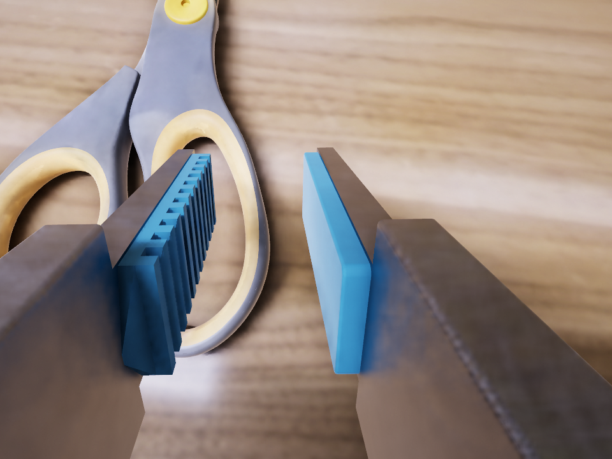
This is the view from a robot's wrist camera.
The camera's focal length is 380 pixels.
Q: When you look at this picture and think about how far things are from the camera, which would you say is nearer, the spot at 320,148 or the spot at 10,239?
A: The spot at 320,148
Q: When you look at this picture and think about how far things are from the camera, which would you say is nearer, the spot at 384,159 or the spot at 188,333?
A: The spot at 188,333
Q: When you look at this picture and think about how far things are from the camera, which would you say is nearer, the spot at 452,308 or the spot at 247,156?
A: The spot at 452,308
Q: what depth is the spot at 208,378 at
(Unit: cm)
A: 10.7 cm
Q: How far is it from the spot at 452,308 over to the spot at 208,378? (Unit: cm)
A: 9.7 cm
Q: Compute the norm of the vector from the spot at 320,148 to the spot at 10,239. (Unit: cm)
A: 10.0 cm
